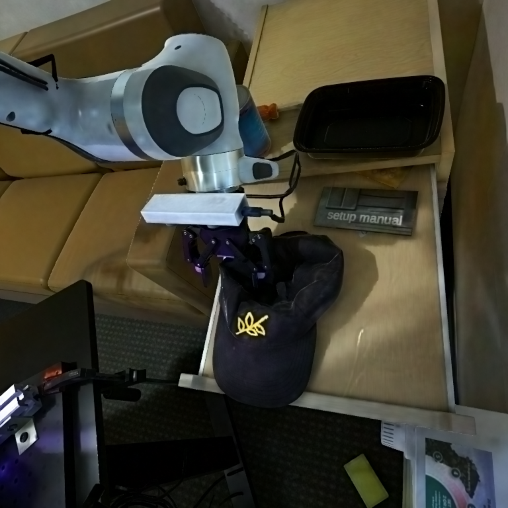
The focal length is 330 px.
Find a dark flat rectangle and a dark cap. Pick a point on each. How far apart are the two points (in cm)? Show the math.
Dark flat rectangle: pixel (378, 211), depth: about 52.9 cm
Dark cap: pixel (293, 295), depth: about 50.7 cm
Difference in the image plane: about 19.1 cm
Depth difference = 52.9 - 50.7 = 2.2 cm
Total distance = sqrt(difference in the image plane^2 + depth difference^2) = sqrt(19.1^2 + 2.2^2) = 19.2 cm
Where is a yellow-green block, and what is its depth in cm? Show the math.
Location: (370, 487)
Edge pixels: (355, 487), (376, 474)
Size in the image = sqrt((376 - 355)^2 + (487 - 474)^2) = 25 px
Real size: about 6.8 cm
Depth = focal length * real size / size in the image = 330 * 6.8 / 25 = 89.8 cm
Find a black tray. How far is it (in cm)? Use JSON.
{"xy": [347, 133], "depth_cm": 57.4}
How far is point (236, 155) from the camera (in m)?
0.430
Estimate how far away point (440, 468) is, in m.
0.434
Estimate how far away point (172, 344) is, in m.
1.359
